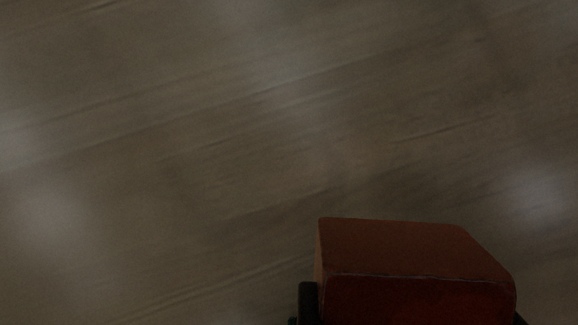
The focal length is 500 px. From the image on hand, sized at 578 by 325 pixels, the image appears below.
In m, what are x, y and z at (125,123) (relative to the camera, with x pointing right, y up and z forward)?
(-0.075, 0.018, 0.229)

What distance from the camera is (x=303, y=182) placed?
0.766 ft

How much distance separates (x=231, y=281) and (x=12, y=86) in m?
0.134

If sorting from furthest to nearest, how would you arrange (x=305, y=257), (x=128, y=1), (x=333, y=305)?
(x=305, y=257) → (x=128, y=1) → (x=333, y=305)

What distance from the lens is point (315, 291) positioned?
0.146m

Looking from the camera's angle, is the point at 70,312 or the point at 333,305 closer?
the point at 333,305

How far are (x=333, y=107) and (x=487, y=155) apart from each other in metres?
0.076

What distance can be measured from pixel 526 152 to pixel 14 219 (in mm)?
242

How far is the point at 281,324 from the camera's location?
0.807 feet

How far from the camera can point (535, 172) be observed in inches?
9.16

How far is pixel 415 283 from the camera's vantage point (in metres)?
0.127

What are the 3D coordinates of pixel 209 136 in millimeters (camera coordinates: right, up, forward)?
(-37, 12, 230)

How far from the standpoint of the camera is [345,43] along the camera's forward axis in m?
0.223

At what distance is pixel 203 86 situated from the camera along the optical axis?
0.742 ft

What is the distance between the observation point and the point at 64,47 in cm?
22.3

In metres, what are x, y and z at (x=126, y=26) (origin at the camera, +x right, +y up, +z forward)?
(-0.072, 0.060, 0.222)

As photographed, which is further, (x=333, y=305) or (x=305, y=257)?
(x=305, y=257)

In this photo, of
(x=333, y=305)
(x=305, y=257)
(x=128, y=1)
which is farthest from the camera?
(x=305, y=257)

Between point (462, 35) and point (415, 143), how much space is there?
0.052 meters

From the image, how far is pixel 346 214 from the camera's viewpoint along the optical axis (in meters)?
0.236

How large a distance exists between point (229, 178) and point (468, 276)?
131mm

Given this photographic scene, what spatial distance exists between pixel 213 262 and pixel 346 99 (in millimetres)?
100

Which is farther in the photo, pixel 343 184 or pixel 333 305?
pixel 343 184
